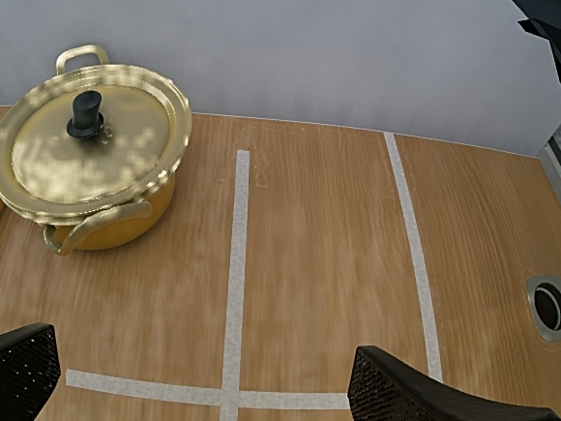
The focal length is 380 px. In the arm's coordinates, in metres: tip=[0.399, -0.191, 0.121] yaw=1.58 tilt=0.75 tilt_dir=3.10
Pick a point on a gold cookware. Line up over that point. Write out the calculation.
Gold cookware: pixel (112, 112)
Where the gripper would land: (205, 405)
Gap right in the picture ≈ -0.090 m
Gap up in the picture ≈ 0.193 m
Picture right, in the arm's axes = (cos(yaw), sin(yaw)) = (cos(1.58), sin(1.58)) = (-0.009, 1.000)
Picture up, in the arm's axes = (-sin(yaw), cos(yaw)) = (-1.000, -0.009)
Move = gap right × picture right + gap up × picture up = -0.090 × (-0.009, 1.000) + 0.193 × (-1.000, -0.009) = (-0.192, -0.092) m
Target = tip + move = (0.399, -0.191) + (-0.192, -0.092) = (0.207, -0.283) m
Distance to move = √((-0.192)² + (-0.092)²) = 0.213 m
Already lined up (within 0.02 m)? 0.213 ≥ 0.02, so no
